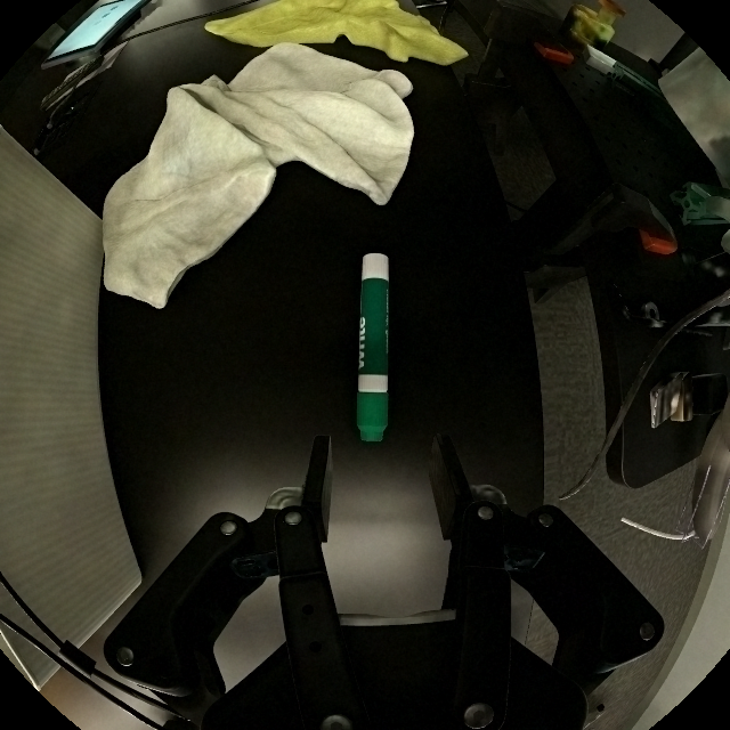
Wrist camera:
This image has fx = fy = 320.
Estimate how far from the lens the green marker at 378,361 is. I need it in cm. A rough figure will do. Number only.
20
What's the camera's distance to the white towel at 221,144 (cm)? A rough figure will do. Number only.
19
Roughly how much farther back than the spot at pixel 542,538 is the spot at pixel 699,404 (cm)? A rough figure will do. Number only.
7
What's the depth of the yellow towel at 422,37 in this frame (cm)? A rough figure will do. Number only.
21
